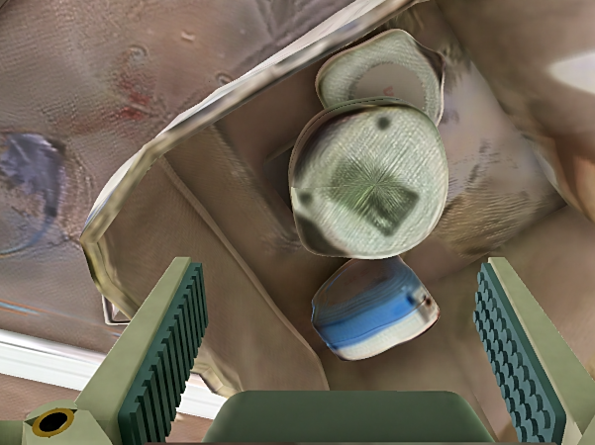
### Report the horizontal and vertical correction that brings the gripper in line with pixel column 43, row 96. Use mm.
144 left and 20 up

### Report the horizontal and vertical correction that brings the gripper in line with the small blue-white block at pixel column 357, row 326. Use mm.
9 right and 73 down

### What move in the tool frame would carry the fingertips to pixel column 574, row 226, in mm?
119 right, 42 down and 115 forward

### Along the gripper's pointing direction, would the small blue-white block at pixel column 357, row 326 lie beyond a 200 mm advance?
no

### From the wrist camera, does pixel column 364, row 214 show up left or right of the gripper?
right

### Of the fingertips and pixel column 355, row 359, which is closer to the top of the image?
the fingertips

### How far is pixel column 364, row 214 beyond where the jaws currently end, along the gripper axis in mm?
75

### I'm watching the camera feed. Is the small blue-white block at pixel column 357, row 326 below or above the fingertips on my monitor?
below

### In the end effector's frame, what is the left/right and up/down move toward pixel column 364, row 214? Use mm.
11 right and 17 down

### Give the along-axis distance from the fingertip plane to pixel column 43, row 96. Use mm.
132

